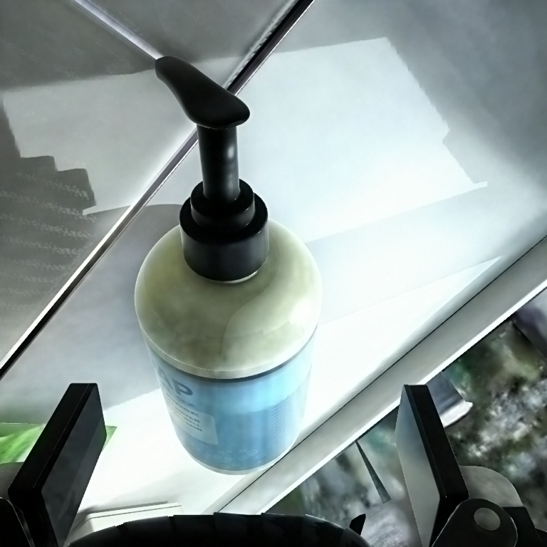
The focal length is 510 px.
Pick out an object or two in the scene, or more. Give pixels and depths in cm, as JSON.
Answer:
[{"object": "pump bottle", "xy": [243, 357], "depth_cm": 16.0}]

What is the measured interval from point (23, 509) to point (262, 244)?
0.301 ft

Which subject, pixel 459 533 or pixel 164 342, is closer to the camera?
pixel 459 533

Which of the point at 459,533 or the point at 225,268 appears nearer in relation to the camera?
the point at 459,533

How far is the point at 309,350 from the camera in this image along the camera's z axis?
18.6 centimetres

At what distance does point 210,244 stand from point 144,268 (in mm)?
38

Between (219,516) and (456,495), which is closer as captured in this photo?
(456,495)

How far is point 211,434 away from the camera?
20.3cm

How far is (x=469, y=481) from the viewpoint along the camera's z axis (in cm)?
11.6

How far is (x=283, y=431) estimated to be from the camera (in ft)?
0.72

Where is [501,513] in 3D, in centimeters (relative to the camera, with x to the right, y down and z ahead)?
(4.6, 4.8, 10.2)

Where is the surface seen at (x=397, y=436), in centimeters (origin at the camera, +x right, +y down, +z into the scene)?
(3.6, 4.7, 14.8)

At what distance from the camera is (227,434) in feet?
0.66

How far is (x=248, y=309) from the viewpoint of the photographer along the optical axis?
15.9 centimetres

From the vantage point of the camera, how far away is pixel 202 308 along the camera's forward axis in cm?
15.8

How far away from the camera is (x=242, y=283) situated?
16.4 cm

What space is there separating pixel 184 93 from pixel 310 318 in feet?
0.27

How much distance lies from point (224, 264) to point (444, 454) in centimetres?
7.9
